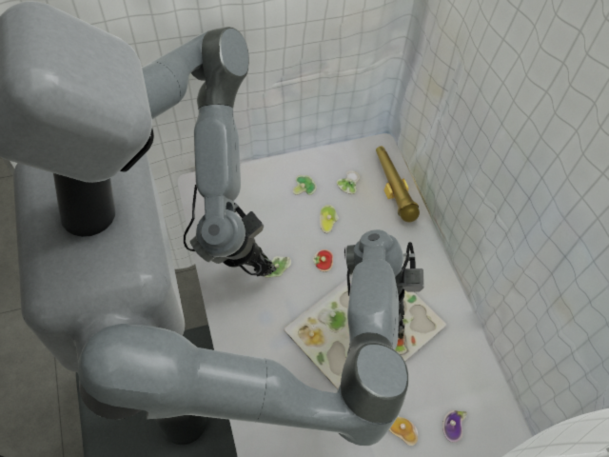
**Question:** Range to the gold toy microphone at [412, 210] in m?
**Answer:** Around 1.60 m.

**Question:** depth of the surface at [326, 367]
(Unit: m)
**Answer:** I'd say 1.43 m.

**Question:** Is the surface at [65, 371] farther from the camera than the surface at [125, 46]?
**Answer:** Yep.

**Question:** how far is the surface at [69, 307] from the gold toy microphone at [412, 210] in real life
(Unit: m)
**Answer:** About 0.97 m, straight-line.

**Question:** Answer this for the image: the surface at [14, 441] closer to the camera than the surface at [244, 61]?
**Answer:** Nope.

**Question:** Can you tell me which is farther away, the surface at [122, 432] or the surface at [69, 307]?
**Answer:** The surface at [122, 432] is the farther one.

**Question:** What is the direct line distance between the surface at [125, 46] and the surface at [14, 441] in m?
**Answer:** The distance is about 1.79 m.

